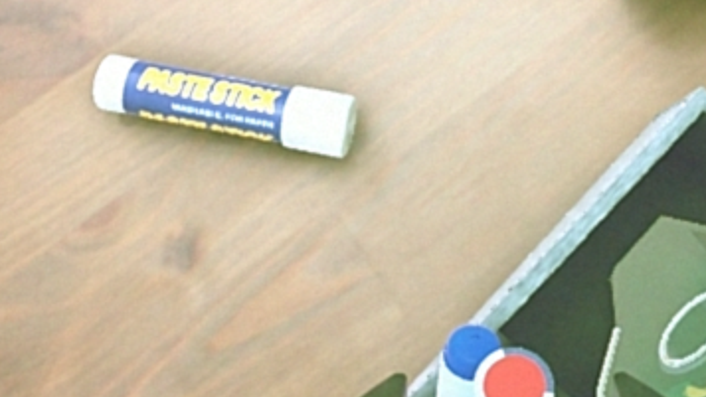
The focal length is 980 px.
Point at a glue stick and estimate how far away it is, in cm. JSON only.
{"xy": [250, 109], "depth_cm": 31.8}
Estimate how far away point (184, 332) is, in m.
0.325
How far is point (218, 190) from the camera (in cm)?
33.3
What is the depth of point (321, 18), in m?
0.342
